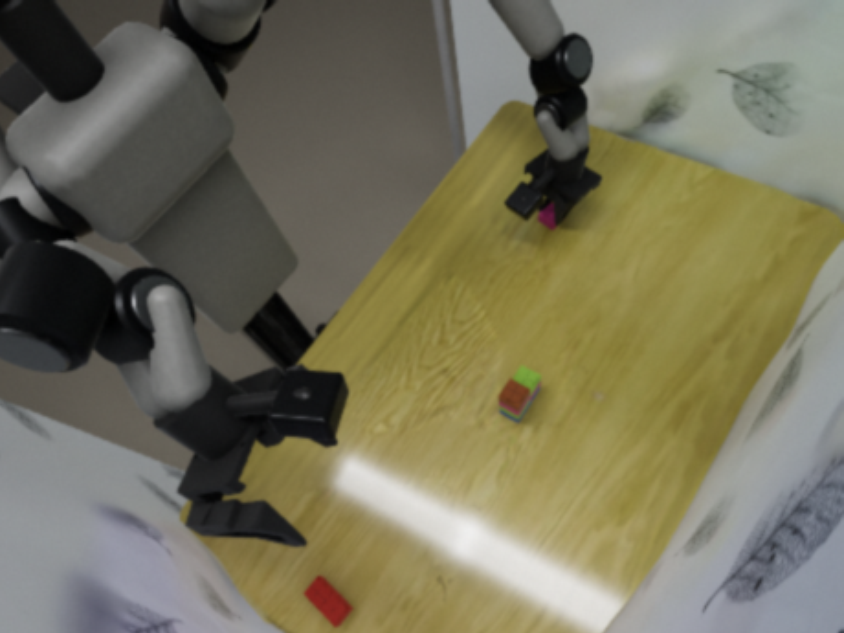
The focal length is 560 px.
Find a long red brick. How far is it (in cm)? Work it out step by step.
Location: (320, 588)
Opposite edges: (310, 583), (344, 618)
Apparent size = √((344 - 310)² + (618 - 583)²) = 49 px
True size ≈ 6.6 cm
Depth = focal length · true size / apparent size = 560 · 6.6 / 49 = 75.4 cm
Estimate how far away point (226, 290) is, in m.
0.80
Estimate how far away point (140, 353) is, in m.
0.37
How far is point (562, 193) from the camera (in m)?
0.85
